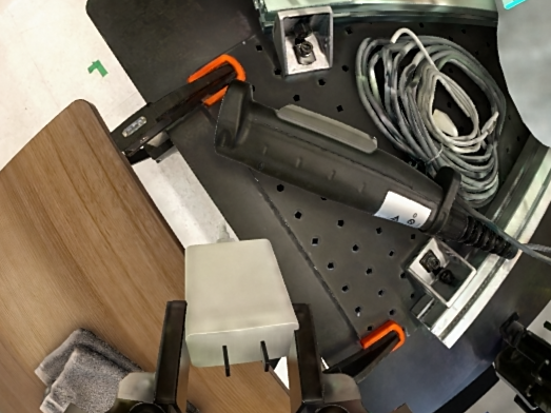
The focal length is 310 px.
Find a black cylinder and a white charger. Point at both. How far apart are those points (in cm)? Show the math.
Black cylinder: pixel (356, 172), depth: about 18.8 cm
White charger: pixel (217, 277), depth: about 11.3 cm
Offset across the image: about 9.6 cm
Depth offset = 18.8 - 11.3 = 7.5 cm
Straight-line distance = sqrt(offset across the image^2 + depth offset^2) = sqrt(9.6^2 + 7.5^2) = 12.2 cm
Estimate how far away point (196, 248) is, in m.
0.13
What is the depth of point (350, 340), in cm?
26.9
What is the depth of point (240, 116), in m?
0.19
